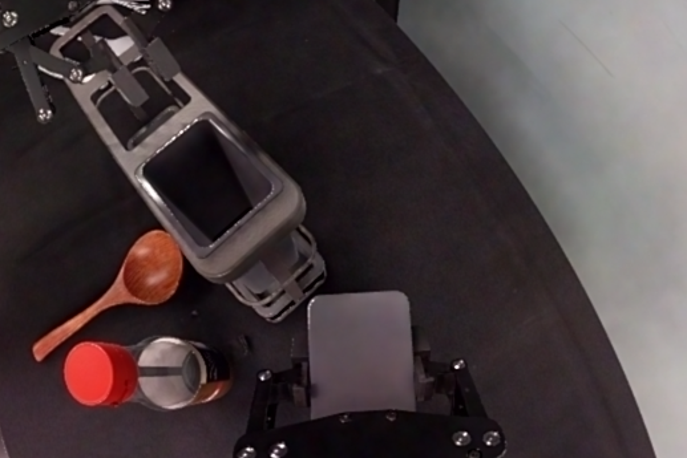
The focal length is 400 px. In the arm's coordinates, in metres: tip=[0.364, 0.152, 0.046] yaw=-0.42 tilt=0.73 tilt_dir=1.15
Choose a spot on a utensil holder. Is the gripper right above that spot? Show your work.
Utensil holder: pixel (242, 242)
Going straight down, the gripper lands at: (352, 353)
Gap right in the picture ~ -0.049 m
Gap up in the picture ~ 0.047 m
Picture right, in the arm's axes = (cos(yaw), sin(yaw)) = (cos(-0.42), sin(-0.42)) = (0.913, -0.408)
Picture up, in the arm's axes = (-sin(yaw), cos(yaw)) = (0.408, 0.913)
Move = gap right * picture right + gap up * picture up = -0.049 * (0.913, -0.408) + 0.047 * (0.408, 0.913) = (-0.026, 0.063) m
Target = tip + move = (0.364, 0.152) + (-0.026, 0.063) = (0.338, 0.215) m
Length of the move = sqrt((-0.026)**2 + 0.063**2) = 0.068 m
Lined up (within 0.02 m)? 0.068 >= 0.02, so no
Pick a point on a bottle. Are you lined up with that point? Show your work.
Bottle: pixel (185, 376)
Going straight down, the gripper lands at: (352, 353)
Gap right in the picture ~ -0.097 m
Gap up in the picture ~ -0.013 m
Picture right, in the arm's axes = (cos(yaw), sin(yaw)) = (cos(-0.42), sin(-0.42)) = (0.913, -0.408)
Picture up, in the arm's axes = (-sin(yaw), cos(yaw)) = (0.408, 0.913)
Move = gap right * picture right + gap up * picture up = -0.097 * (0.913, -0.408) + (-0.013) * (0.408, 0.913) = (-0.094, 0.028) m
Target = tip + move = (0.364, 0.152) + (-0.094, 0.028) = (0.270, 0.180) m
Length of the move = sqrt((-0.094)**2 + 0.028**2) = 0.098 m
Lined up (within 0.02 m)? 0.098 >= 0.02, so no
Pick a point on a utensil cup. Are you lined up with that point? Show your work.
Utensil cup: pixel (207, 169)
Going straight down, the gripper lands at: (352, 353)
Gap right in the picture ~ -0.081 m
Gap up in the picture ~ 0.106 m
Picture right, in the arm's axes = (cos(yaw), sin(yaw)) = (cos(-0.42), sin(-0.42)) = (0.913, -0.408)
Picture up, in the arm's axes = (-sin(yaw), cos(yaw)) = (0.408, 0.913)
Move = gap right * picture right + gap up * picture up = -0.081 * (0.913, -0.408) + 0.106 * (0.408, 0.913) = (-0.031, 0.130) m
Target = tip + move = (0.364, 0.152) + (-0.031, 0.130) = (0.333, 0.282) m
Length of the move = sqrt((-0.031)**2 + 0.130**2) = 0.134 m
Lined up (within 0.02 m)? 0.134 >= 0.02, so no
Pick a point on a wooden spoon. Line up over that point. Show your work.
Wooden spoon: pixel (160, 276)
Going straight down, the gripper lands at: (352, 353)
Gap right in the picture ~ -0.166 m
Gap up in the picture ~ 0.069 m
Picture right, in the arm's axes = (cos(yaw), sin(yaw)) = (cos(-0.42), sin(-0.42)) = (0.913, -0.408)
Picture up, in the arm's axes = (-sin(yaw), cos(yaw)) = (0.408, 0.913)
Move = gap right * picture right + gap up * picture up = -0.166 * (0.913, -0.408) + 0.069 * (0.408, 0.913) = (-0.123, 0.131) m
Target = tip + move = (0.364, 0.152) + (-0.123, 0.131) = (0.241, 0.283) m
Length of the move = sqrt((-0.123)**2 + 0.131**2) = 0.180 m
Lined up before the move (within 0.02 m)? 0.180 >= 0.02, so no
